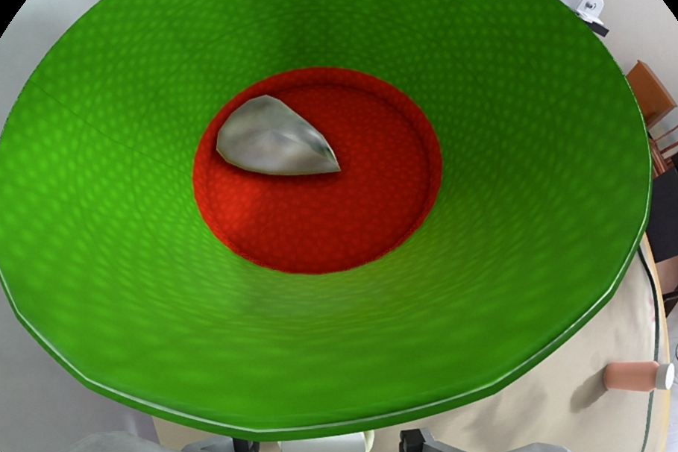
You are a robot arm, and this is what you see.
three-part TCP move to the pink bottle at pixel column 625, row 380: right by 314 millimetres, down by 36 millimetres and forward by 44 millimetres
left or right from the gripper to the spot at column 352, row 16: right
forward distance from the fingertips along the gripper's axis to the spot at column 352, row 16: 56 millimetres
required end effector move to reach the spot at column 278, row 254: left by 46 millimetres, up by 109 millimetres and forward by 91 millimetres
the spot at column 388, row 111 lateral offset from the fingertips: right by 56 millimetres
